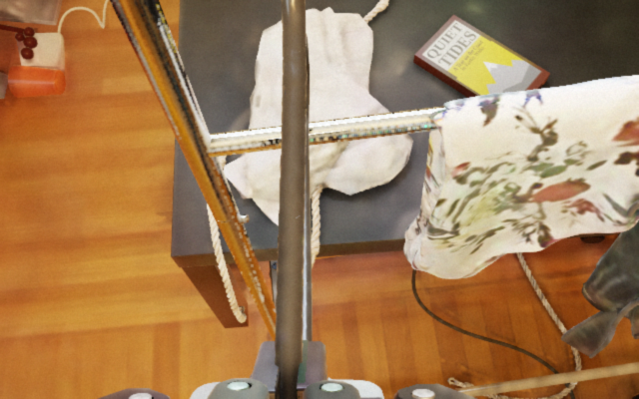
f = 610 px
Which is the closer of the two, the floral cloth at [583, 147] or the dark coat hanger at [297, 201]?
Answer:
The dark coat hanger.
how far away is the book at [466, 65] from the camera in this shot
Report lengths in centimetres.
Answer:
95.9 cm.
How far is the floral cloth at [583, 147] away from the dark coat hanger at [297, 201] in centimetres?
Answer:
40.5 cm.
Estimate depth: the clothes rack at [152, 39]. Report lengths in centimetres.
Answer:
33.6 cm.
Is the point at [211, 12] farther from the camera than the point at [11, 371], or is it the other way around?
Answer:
The point at [11, 371].
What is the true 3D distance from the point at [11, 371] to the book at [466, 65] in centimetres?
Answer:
107.1 cm.
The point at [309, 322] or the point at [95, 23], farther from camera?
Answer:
The point at [95, 23].
